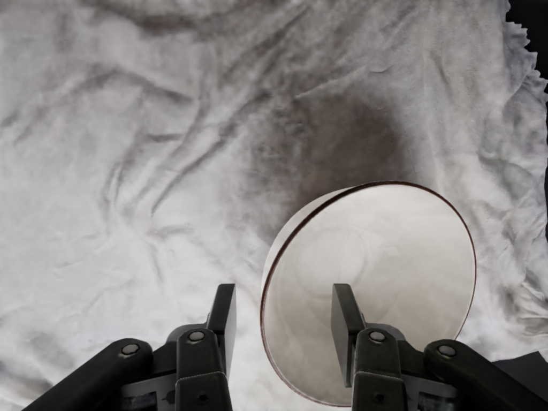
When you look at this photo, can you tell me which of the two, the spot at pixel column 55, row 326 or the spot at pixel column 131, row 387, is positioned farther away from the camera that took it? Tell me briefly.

I'd go with the spot at pixel column 55, row 326.

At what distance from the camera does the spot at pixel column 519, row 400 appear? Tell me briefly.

Maybe 3in.

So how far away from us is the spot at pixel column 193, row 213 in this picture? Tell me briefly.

It's roughly 8in from the lens.

